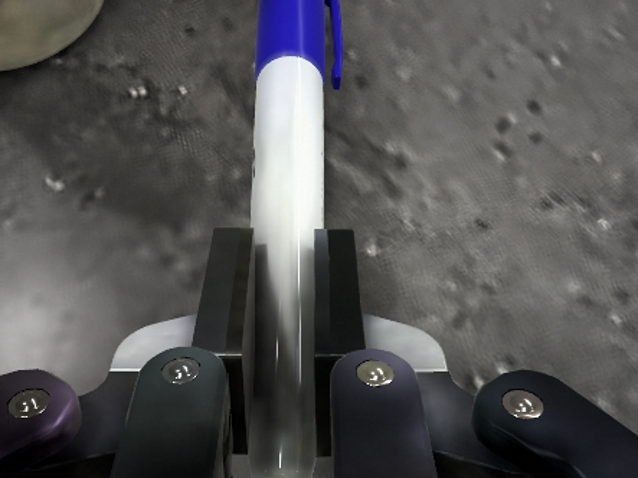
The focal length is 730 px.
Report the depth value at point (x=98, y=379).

Roughly 7.1 in

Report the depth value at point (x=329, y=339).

Roughly 4.2 in

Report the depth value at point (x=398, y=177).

Roughly 8.1 in

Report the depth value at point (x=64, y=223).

Roughly 7.8 in

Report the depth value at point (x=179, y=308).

Roughly 7.4 in

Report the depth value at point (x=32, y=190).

Roughly 7.9 in

